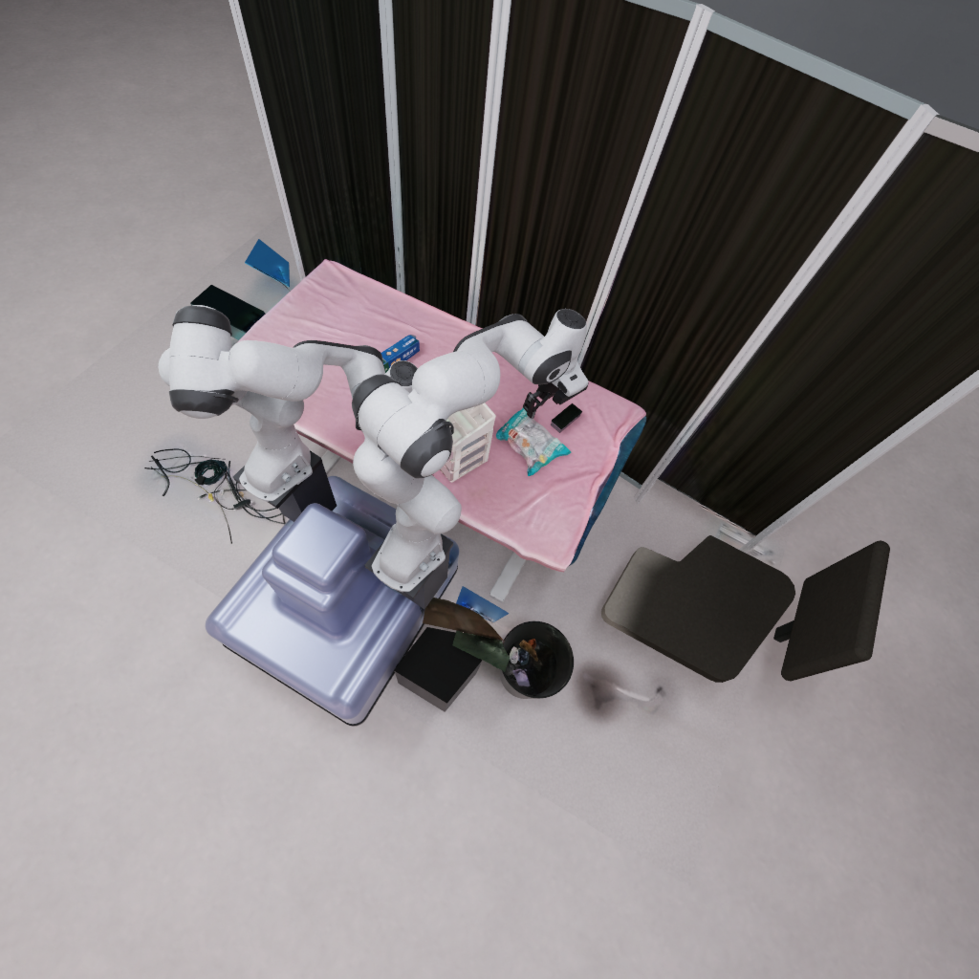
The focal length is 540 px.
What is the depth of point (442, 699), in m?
1.845
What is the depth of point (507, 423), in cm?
181.1
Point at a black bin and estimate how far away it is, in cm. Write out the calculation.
Pixel: (551, 660)
Opposite edges: (536, 621), (536, 698)
Apparent span = 698 - 621 = 77 px
Physical span ≈ 28.7 cm
Distance = focal length × physical span / apparent span = 540 × 28.7 / 77 = 201.3 cm
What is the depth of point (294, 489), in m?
1.650
